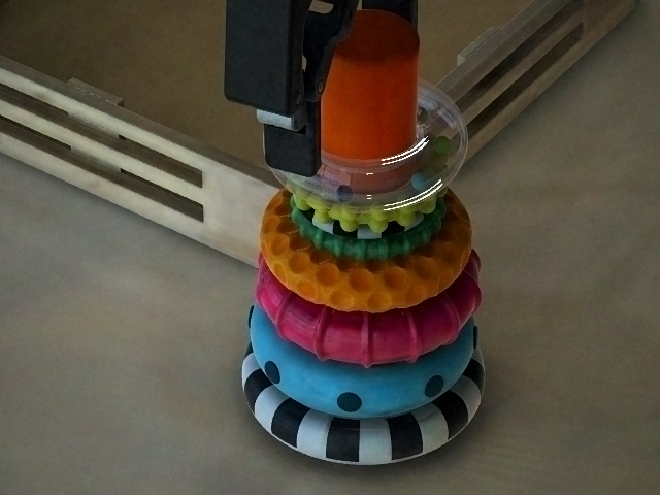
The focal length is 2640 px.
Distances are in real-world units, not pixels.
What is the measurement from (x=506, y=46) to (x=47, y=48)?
0.245 m

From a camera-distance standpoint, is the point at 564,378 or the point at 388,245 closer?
the point at 388,245

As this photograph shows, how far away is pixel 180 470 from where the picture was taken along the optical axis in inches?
44.40

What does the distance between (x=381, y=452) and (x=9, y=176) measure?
0.276 meters

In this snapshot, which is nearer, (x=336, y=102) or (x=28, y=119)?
(x=336, y=102)

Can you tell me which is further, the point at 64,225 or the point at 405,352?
the point at 64,225

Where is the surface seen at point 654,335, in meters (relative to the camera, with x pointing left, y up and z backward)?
(-0.147, -0.040, -1.198)

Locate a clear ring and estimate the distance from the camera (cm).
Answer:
(399, 183), 104.5 cm

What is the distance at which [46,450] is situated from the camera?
1137 mm

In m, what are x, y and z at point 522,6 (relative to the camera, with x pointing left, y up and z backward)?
(-0.102, 0.128, -1.399)

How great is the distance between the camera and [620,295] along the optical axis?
1.220 meters

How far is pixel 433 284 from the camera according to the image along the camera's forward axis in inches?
42.43

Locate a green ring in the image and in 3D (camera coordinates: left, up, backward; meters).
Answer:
(392, 245), at (-0.025, 0.001, -1.074)

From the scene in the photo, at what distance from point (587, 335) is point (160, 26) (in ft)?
1.041

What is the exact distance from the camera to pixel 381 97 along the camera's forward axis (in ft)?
3.412

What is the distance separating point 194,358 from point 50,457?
0.288 ft

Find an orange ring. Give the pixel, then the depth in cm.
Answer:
(316, 264), 107.5 cm

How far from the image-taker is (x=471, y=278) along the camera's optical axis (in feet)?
3.632

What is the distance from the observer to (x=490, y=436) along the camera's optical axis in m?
1.145

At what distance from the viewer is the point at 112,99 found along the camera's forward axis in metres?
1.247
